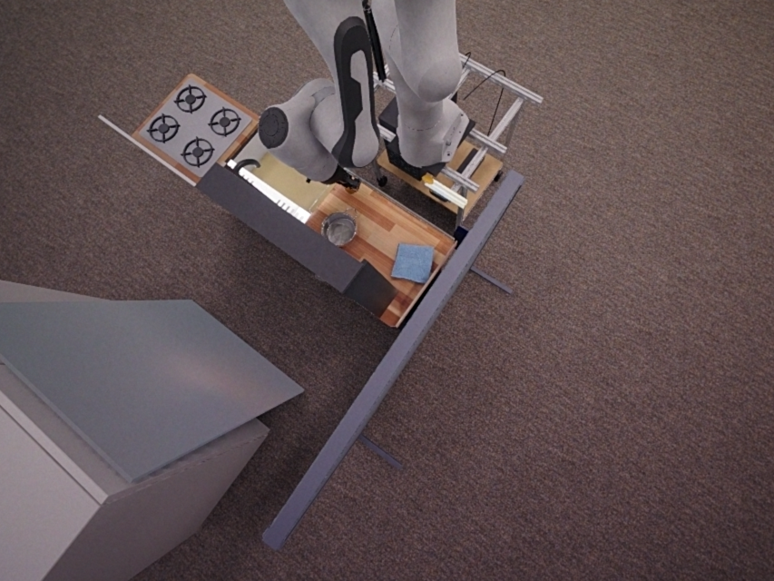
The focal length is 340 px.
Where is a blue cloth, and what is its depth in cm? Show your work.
Pixel: (412, 260)
Opposite edges: (395, 257), (431, 265)
Span in pixels = √((431 − 395)² + (265 − 257)²) = 37 px
Actual span ≈ 10.0 cm
Distance from the camera = focal length × actual span ÷ span in pixels = 340 × 10.0 ÷ 37 = 91.9 cm
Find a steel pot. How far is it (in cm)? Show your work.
Pixel: (342, 227)
Opposite edges: (321, 227), (356, 227)
Span in pixels = 356 − 321 = 35 px
Actual span ≈ 9.7 cm
Distance from the camera = focal length × actual span ÷ span in pixels = 340 × 9.7 ÷ 35 = 94.2 cm
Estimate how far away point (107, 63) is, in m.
1.799
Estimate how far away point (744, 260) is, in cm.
141.6
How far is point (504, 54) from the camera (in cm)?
168.0
